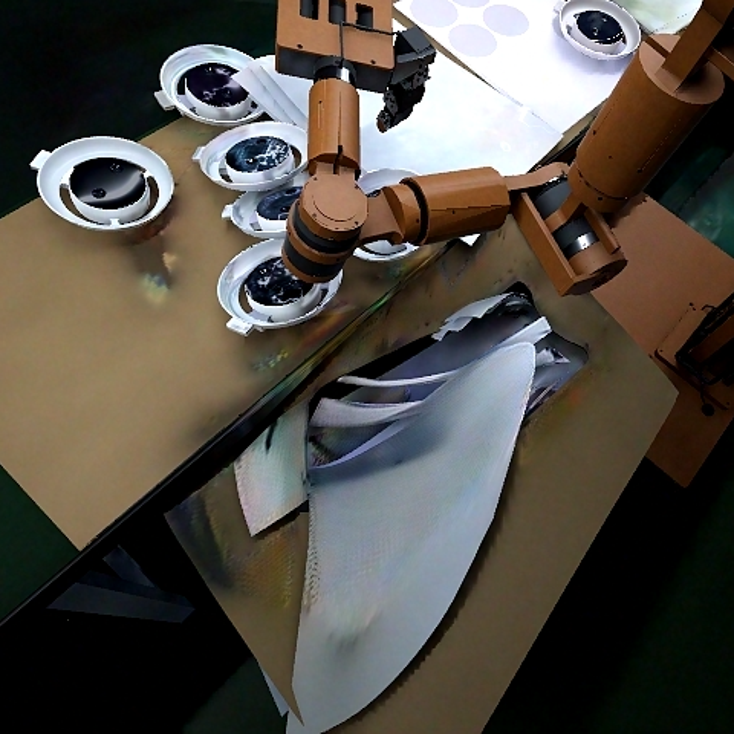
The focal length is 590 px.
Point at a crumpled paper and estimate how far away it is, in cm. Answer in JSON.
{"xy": [412, 503], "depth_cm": 71.9}
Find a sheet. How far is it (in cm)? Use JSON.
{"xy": [240, 77], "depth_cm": 81.6}
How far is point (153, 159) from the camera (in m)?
0.771
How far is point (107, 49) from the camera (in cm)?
88.8
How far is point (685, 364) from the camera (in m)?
1.200
